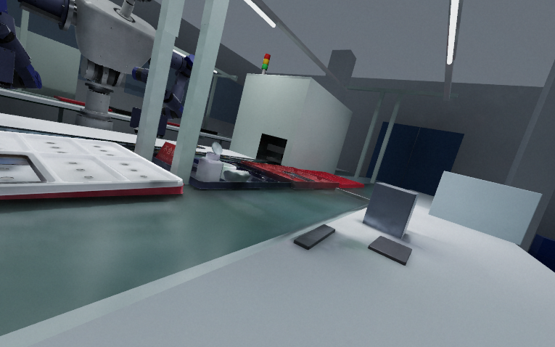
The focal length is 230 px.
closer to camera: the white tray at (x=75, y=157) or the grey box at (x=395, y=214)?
The white tray.
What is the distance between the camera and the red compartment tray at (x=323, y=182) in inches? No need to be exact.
48 inches.
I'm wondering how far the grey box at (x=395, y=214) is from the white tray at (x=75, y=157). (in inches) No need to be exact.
32 inches.
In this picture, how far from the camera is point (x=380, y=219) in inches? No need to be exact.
26 inches.
